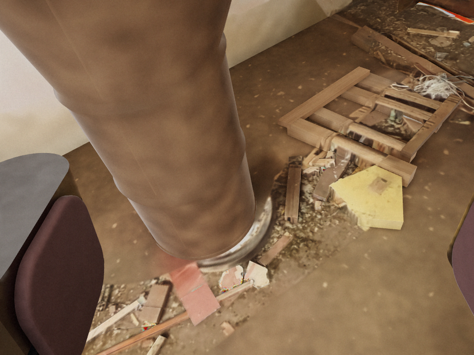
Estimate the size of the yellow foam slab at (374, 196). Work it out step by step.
Actual size: about 22.3 cm
Opposite edges: (329, 192), (402, 199)
Size in pixels = sqrt((402 - 329)^2 + (199 - 192)^2) = 73 px
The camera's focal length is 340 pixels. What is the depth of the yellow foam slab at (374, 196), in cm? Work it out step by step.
Depth = focal length * actual size / size in pixels = 340 * 22.3 / 73 = 103.9 cm
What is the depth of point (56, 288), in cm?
6.5
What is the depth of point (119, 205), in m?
1.291
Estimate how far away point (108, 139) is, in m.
0.709
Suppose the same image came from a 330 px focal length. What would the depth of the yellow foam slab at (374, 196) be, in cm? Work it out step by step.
Depth = focal length * actual size / size in pixels = 330 * 22.3 / 73 = 100.8 cm
